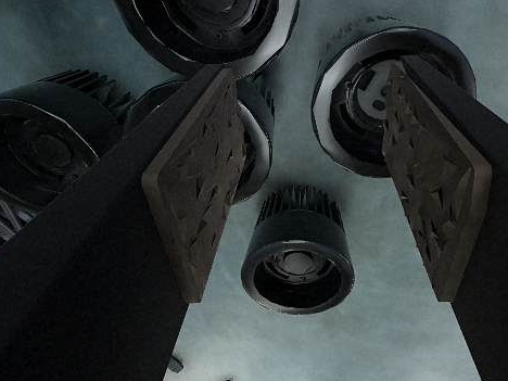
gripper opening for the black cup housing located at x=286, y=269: 5.6 cm
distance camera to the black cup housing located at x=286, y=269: 19.1 cm
